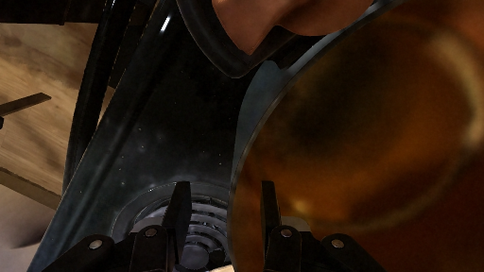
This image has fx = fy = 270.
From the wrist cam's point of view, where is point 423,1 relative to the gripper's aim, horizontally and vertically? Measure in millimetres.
right 130 / up 103
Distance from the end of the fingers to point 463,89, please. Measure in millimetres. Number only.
225
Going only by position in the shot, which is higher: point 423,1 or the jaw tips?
point 423,1
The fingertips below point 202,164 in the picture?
yes
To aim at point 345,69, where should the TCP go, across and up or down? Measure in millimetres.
right 95 / up 55
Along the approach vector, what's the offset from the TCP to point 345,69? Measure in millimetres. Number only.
102
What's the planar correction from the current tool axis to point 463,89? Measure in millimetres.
right 198 / up 38
